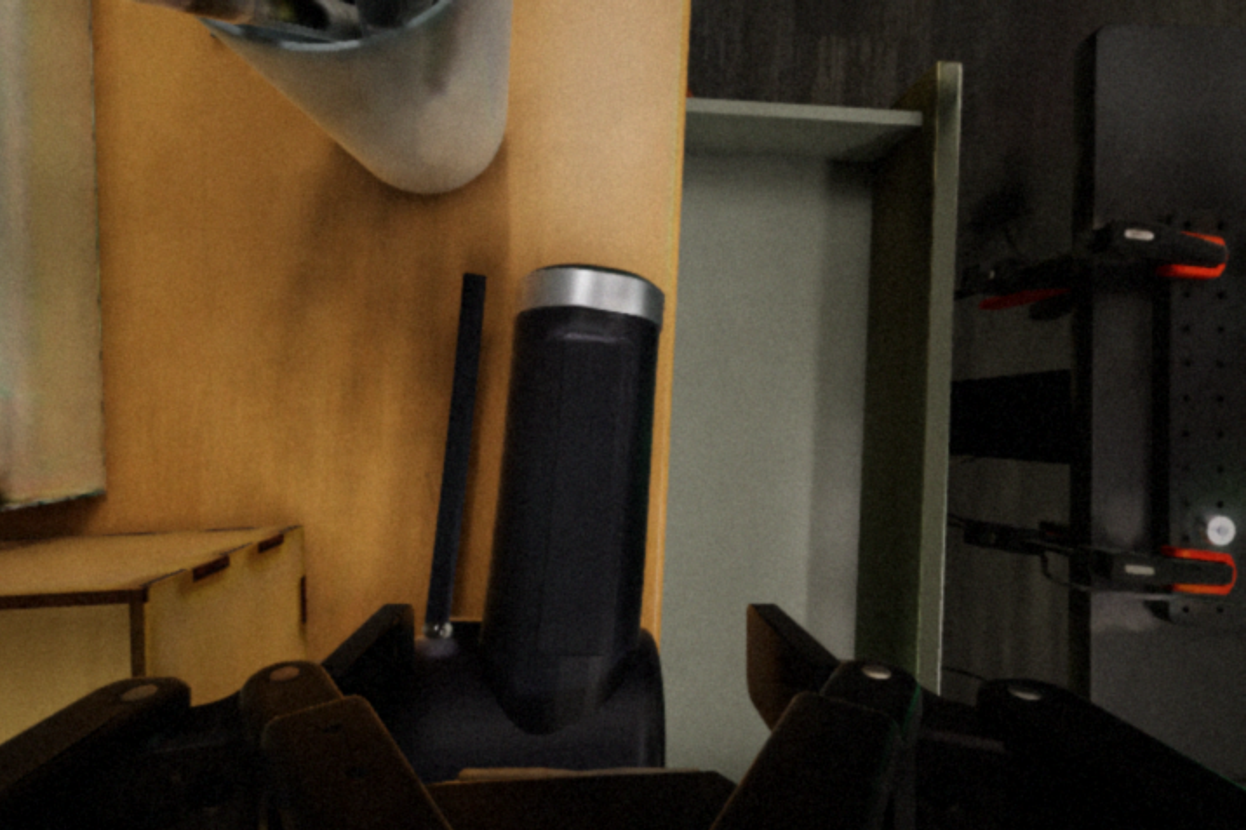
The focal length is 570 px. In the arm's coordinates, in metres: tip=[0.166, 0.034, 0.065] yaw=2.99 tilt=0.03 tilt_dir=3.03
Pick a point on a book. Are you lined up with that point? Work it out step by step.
Book: at (49, 246)
Spot straight below the gripper: (580, 619)
Gap right in the image ≈ -0.170 m
Gap up in the image ≈ 0.110 m
Image right, in the arm's axes = (cos(yaw), sin(yaw)) = (cos(2.99), sin(2.99)) = (-0.989, 0.151)
Image up, in the arm's axes = (-sin(yaw), cos(yaw)) = (-0.151, -0.989)
Move = gap right × image right + gap up × image up = -0.170 × (-0.989, 0.151) + 0.110 × (-0.151, -0.989) = (0.152, -0.134) m
New position = tip + move = (0.166, 0.034) + (0.152, -0.134) = (0.318, -0.100) m
Length of the move = √(0.152² + (-0.134)²) = 0.203 m
Lined up (within 0.02 m)? 0.203 ≥ 0.02, so no
